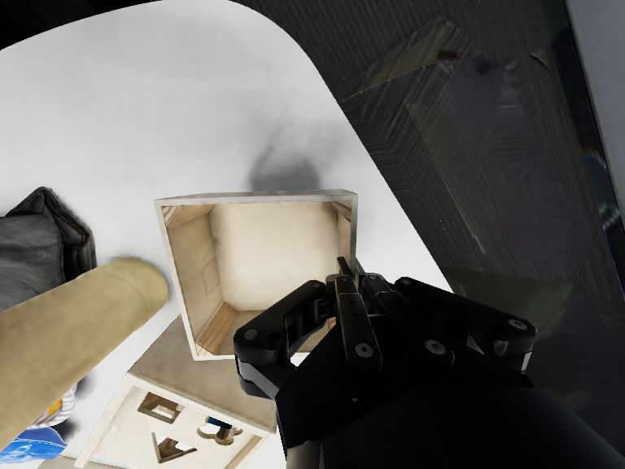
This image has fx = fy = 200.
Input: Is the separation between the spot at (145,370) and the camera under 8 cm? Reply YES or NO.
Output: NO
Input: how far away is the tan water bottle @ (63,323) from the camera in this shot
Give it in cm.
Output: 17.6
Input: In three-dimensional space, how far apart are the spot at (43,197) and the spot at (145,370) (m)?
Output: 0.256
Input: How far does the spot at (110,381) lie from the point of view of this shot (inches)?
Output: 13.5
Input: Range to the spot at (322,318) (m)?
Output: 0.118
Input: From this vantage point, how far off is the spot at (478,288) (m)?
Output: 1.163
